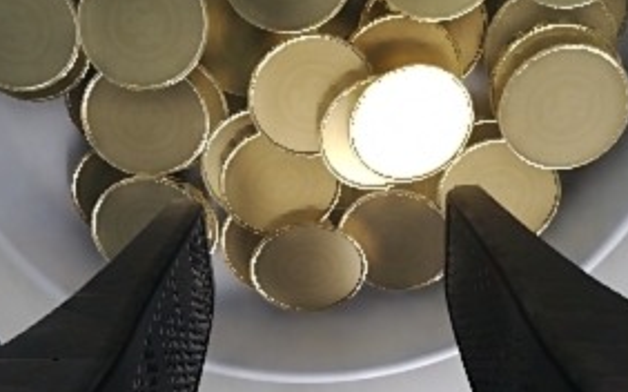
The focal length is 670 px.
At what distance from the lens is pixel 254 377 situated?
19.9cm

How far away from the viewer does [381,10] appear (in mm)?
166

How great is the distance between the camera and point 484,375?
10.5cm

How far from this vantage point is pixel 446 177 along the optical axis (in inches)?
7.23

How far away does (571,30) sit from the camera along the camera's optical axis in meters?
0.165

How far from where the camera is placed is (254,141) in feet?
0.579

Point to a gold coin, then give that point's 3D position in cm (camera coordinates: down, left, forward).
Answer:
(582, 90), at (-2.7, -6.8, 16.9)

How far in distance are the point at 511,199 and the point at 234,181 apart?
0.249ft

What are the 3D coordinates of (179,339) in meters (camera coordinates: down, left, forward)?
(0.022, 0.021, 0.104)

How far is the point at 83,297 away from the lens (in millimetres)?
88

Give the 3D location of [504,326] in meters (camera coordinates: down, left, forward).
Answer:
(0.017, -0.025, 0.092)

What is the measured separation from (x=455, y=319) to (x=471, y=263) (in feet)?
0.056

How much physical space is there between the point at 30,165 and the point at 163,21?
61 mm

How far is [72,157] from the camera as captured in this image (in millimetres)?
189

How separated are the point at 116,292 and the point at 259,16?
92 mm
